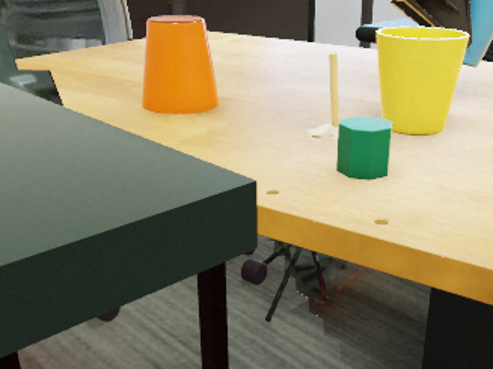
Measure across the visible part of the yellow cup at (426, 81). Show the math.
Physical size ≈ 6.5 cm
Edges: (379, 81), (457, 81)
Size in pixels = 457 - 379 = 78 px
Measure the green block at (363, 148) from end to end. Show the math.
Physical size ≈ 4.5 cm
Edges: (362, 179), (365, 117)
Size in pixels = √((365 - 362)² + (179 - 117)²) = 62 px
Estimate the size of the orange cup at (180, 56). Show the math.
Physical size ≈ 9.6 cm
Edges: (180, 15), (180, 114)
Size in pixels = 114 - 15 = 99 px
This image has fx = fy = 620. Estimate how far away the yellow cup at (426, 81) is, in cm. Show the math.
Distance = focal length × physical size / size in pixels = 620 × 6.5 / 78 = 51.7 cm
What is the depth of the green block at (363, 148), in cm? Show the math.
Distance = focal length × physical size / size in pixels = 620 × 4.5 / 62 = 45.0 cm
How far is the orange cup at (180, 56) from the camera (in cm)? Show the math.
Distance = focal length × physical size / size in pixels = 620 × 9.6 / 99 = 60.1 cm
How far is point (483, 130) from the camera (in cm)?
55.6
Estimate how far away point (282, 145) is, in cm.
51.0
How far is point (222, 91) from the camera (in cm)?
68.8
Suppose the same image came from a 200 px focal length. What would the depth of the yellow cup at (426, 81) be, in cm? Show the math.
Distance = focal length × physical size / size in pixels = 200 × 6.5 / 78 = 16.7 cm
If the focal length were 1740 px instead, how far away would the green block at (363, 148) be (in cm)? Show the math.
Distance = focal length × physical size / size in pixels = 1740 × 4.5 / 62 = 126.3 cm
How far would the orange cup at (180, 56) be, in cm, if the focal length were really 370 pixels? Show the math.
Distance = focal length × physical size / size in pixels = 370 × 9.6 / 99 = 35.9 cm
